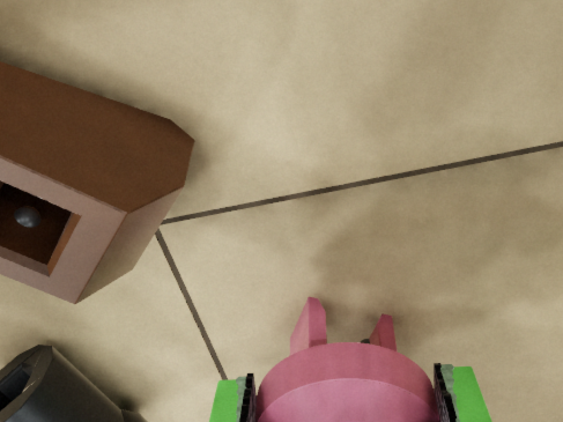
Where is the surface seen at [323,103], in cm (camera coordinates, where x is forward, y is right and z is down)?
(13.3, 0.8, -2.1)

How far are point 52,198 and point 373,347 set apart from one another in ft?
0.238

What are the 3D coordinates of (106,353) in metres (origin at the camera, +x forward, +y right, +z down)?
(0.183, -0.047, 0.038)

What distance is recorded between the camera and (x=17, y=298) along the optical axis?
6.76 inches

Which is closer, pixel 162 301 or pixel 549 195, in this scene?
pixel 549 195

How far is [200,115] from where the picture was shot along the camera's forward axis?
5.32 inches

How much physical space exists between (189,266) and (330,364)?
44 millimetres

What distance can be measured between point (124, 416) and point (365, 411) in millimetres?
78

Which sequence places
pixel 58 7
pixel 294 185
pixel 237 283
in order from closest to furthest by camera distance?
1. pixel 58 7
2. pixel 294 185
3. pixel 237 283

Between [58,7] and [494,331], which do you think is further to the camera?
[494,331]

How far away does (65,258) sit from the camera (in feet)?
0.377

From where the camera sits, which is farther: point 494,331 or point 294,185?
point 494,331

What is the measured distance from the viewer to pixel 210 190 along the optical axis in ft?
0.479

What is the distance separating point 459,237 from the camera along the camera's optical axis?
0.514 ft

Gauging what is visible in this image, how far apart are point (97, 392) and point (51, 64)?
0.091 meters

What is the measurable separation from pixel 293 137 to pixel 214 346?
2.73 inches

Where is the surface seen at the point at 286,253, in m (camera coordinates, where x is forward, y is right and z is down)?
(0.161, 0.001, 0.010)

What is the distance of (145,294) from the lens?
170mm

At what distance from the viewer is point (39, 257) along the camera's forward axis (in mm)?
118

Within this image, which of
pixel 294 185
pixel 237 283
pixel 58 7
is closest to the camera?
pixel 58 7

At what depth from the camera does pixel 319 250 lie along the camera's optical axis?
0.524 feet

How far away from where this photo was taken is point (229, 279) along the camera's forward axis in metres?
0.166

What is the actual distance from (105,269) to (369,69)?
0.061 meters
